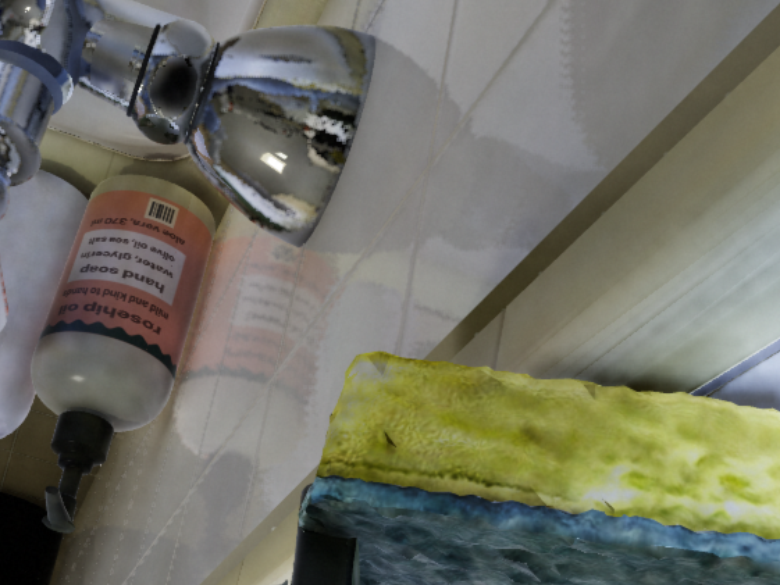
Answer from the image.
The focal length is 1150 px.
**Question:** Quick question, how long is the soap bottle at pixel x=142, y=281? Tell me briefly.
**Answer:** It measures roughly 0.126 metres.

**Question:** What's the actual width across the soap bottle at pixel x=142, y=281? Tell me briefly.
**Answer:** Around 0.069 metres across.

